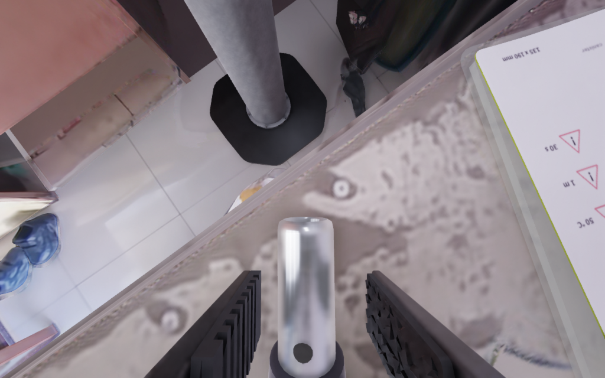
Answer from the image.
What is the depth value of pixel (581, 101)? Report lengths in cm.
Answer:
8.4 cm.
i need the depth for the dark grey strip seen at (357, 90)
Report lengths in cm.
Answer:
Roughly 90.5 cm.
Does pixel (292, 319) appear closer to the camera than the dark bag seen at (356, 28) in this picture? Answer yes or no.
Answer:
yes
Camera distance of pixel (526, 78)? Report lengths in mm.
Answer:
The camera is 86 mm from pixel (526, 78).
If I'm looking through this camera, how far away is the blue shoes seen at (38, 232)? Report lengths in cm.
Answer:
The blue shoes seen at (38, 232) sits about 82.2 cm away.
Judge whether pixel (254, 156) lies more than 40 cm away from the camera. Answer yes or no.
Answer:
yes
